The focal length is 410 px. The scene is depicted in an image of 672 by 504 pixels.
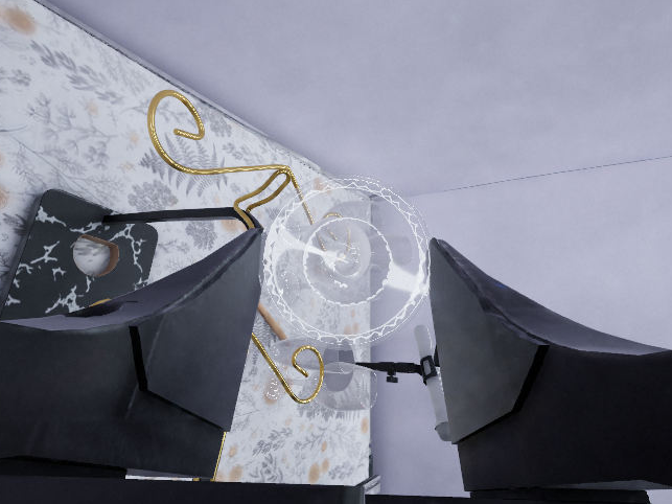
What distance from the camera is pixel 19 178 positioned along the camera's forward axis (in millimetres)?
454

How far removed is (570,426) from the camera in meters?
0.062

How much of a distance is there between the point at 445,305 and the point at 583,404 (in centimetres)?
6.7

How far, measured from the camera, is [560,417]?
0.064 meters

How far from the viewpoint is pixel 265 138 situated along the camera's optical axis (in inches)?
32.27

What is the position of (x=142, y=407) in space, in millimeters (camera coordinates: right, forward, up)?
(-35, 76, -28)

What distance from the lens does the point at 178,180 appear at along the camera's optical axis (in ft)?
2.041

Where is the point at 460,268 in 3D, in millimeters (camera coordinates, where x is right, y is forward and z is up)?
(36, 115, -5)

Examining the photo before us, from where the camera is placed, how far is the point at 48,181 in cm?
47.7

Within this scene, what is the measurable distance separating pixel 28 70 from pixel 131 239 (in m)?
0.215

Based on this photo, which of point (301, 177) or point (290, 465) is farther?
point (301, 177)

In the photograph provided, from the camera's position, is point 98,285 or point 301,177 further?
point 301,177

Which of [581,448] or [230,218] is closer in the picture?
[581,448]

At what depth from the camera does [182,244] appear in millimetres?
618

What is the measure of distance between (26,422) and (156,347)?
0.026 metres

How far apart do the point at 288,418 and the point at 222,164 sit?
19.03 inches

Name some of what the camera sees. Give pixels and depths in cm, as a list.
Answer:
- wine glass rack (36, 293): 44.0 cm
- black round stand (406, 366): 82.9 cm

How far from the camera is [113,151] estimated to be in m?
0.543
